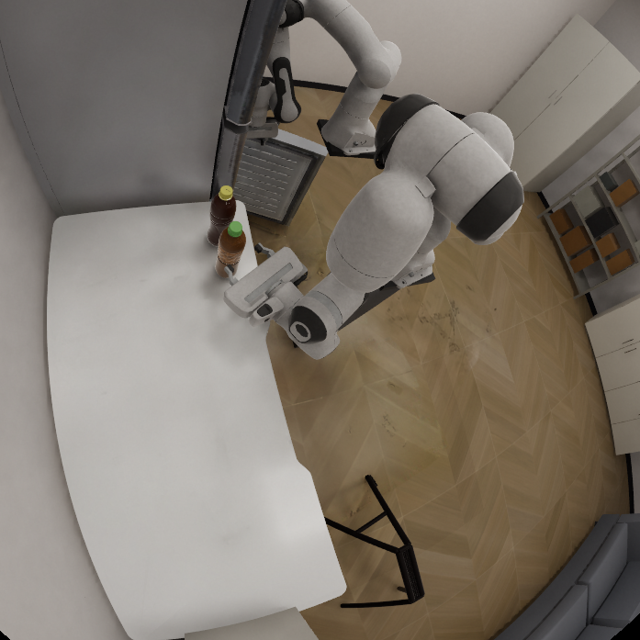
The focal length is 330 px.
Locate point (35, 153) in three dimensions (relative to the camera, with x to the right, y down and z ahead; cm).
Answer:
(-68.6, -36.4, 49.9)

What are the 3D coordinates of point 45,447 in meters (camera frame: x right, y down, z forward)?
(-0.616, 0.325, 0.533)

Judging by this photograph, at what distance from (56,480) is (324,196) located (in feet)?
6.555

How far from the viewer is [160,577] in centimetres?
56.4

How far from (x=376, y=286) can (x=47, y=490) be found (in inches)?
31.23

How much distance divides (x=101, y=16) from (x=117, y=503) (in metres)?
0.994

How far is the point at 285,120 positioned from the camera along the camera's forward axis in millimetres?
988

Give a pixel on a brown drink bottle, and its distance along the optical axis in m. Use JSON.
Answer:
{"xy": [231, 246], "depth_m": 0.691}

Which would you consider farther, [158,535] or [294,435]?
[294,435]

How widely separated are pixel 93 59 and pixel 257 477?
0.968m

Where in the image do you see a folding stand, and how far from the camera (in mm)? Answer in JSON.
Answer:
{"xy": [409, 568], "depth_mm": 1064}

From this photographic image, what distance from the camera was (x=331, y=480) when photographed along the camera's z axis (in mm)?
1503

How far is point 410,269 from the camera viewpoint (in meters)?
0.845

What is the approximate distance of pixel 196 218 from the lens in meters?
0.865

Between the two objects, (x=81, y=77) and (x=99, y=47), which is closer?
(x=99, y=47)

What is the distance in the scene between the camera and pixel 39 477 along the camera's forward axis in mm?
464

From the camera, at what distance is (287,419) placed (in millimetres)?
1525

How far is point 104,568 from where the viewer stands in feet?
1.695

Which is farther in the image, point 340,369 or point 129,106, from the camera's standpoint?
point 340,369
